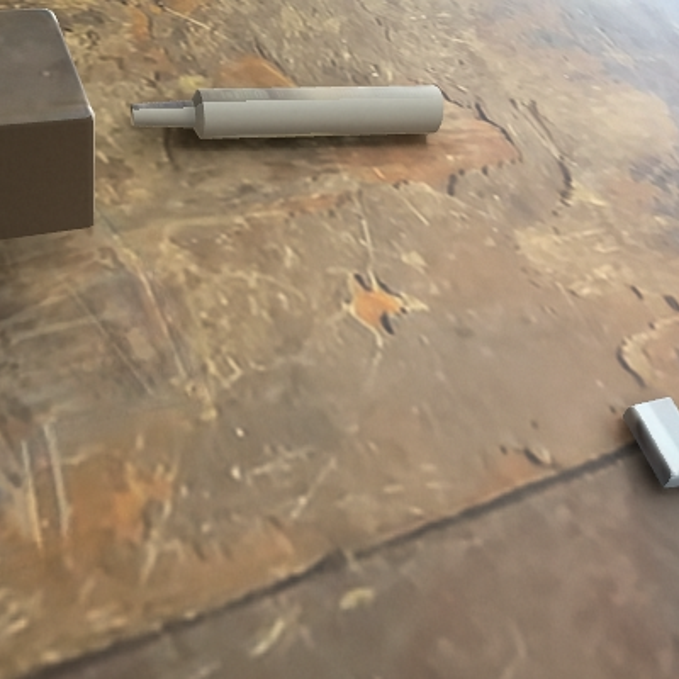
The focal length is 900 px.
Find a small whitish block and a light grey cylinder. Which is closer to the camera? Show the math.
Small whitish block: at (667, 440), depth ≈ 28.6 cm
Light grey cylinder: at (379, 107), depth ≈ 33.6 cm
Depths: 28.6 < 33.6
Answer: small whitish block
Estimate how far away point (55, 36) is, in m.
0.241
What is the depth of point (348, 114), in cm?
33.1
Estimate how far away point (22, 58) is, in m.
0.233
